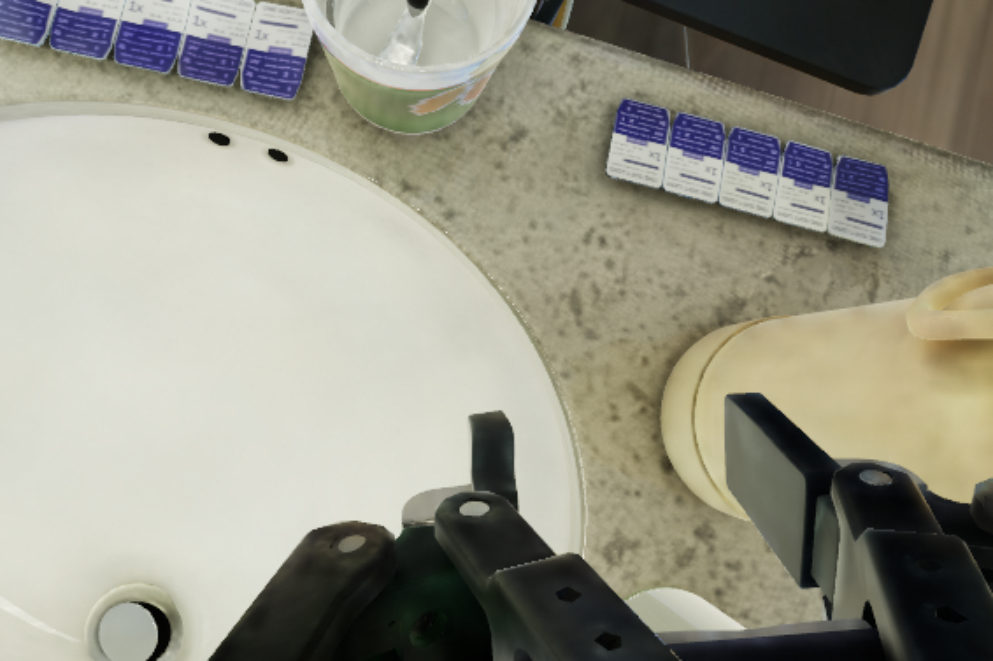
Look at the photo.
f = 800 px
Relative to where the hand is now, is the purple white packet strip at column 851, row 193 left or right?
right
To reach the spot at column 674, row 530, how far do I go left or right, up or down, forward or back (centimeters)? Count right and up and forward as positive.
(+7.7, -13.4, +18.8)
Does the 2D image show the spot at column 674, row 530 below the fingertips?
yes
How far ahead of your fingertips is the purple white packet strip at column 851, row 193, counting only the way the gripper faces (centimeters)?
24.5
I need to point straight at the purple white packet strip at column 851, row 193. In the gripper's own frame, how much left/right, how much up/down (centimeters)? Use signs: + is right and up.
(+17.6, +2.2)
